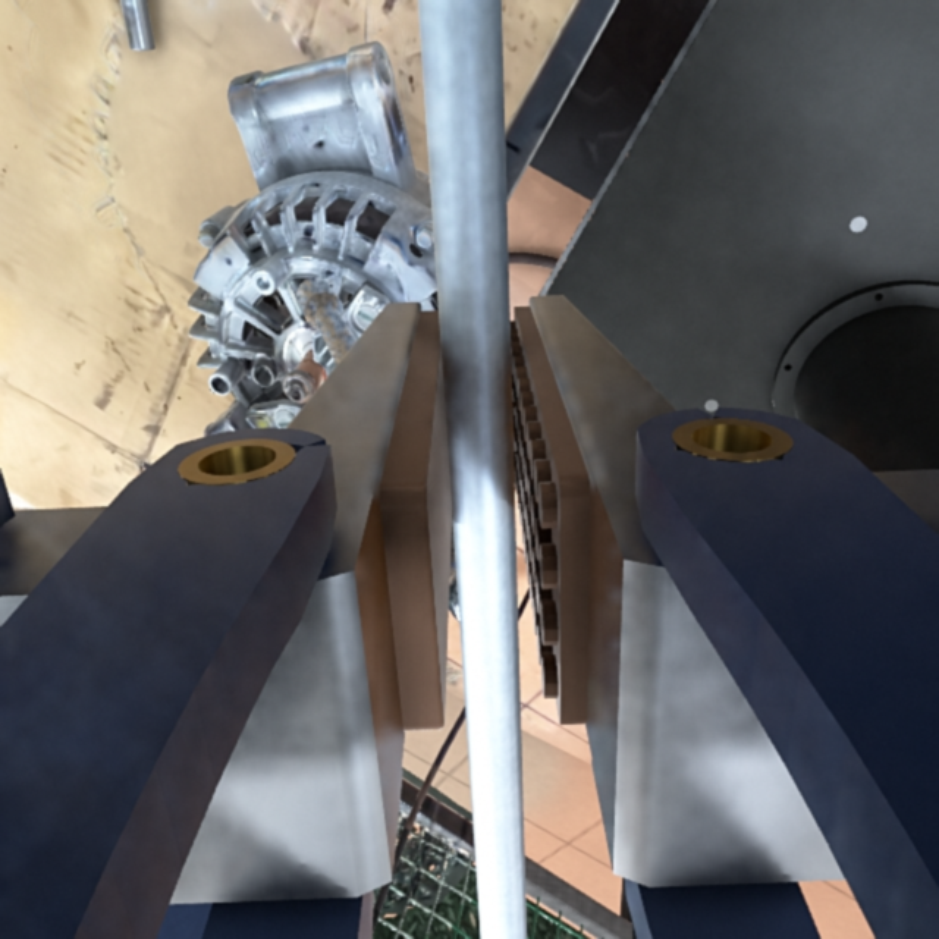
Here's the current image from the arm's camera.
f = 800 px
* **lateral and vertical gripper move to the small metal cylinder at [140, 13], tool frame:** left by 15.5 cm, then up by 7.7 cm
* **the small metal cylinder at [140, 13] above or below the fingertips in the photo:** above
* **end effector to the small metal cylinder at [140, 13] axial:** 33.3 cm
